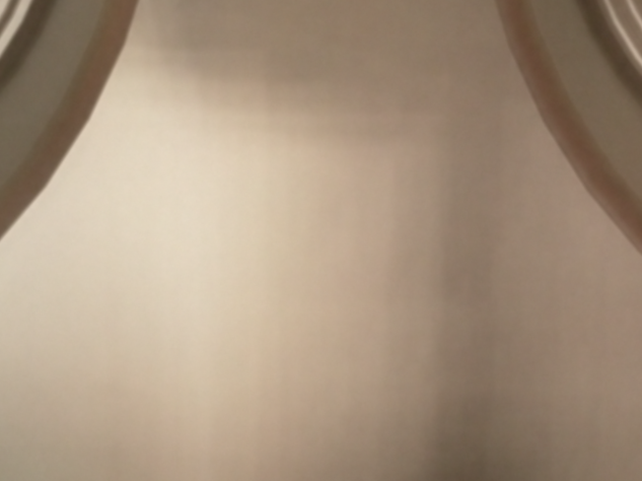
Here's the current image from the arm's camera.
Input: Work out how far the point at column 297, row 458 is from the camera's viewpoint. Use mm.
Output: 75 mm, roughly.
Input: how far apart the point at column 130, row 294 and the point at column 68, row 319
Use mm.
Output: Roughly 4 mm in a straight line.
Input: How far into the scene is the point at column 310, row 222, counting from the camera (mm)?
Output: Approximately 73 mm.
